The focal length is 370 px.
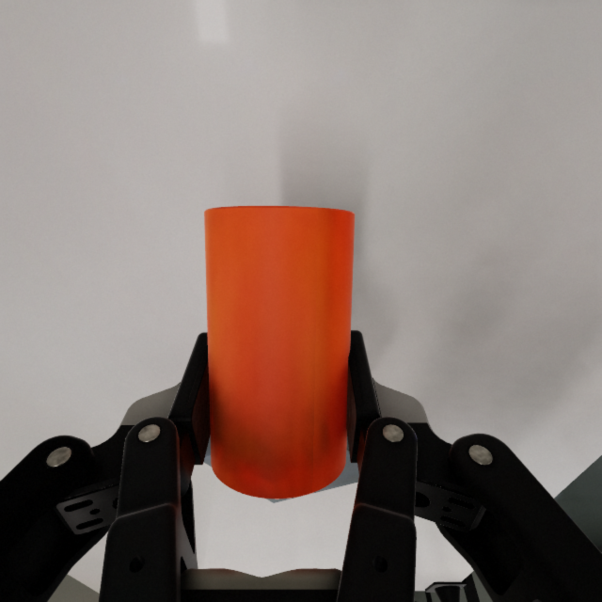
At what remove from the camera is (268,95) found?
172mm

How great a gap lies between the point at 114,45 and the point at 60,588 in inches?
66.88

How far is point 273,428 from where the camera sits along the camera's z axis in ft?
0.33

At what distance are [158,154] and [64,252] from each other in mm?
95

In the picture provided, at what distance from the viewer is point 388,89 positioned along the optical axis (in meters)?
0.17

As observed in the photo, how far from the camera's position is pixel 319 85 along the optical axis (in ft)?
0.56

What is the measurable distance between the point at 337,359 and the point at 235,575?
0.06m

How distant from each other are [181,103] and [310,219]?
12.4 centimetres

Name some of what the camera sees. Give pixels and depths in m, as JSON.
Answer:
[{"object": "orange cylinder", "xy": [262, 262], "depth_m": 0.094}]

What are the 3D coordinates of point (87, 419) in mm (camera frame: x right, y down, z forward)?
(-206, 115, 356)

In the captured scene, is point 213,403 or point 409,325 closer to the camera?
point 213,403

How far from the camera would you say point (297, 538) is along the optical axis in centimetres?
59.3

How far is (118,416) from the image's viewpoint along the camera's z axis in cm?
35.2

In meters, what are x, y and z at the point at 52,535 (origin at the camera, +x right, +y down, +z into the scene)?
(-0.057, 0.054, 0.085)

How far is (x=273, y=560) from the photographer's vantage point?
0.67 m

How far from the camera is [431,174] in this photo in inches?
7.80

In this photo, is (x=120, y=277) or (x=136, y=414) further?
(x=120, y=277)
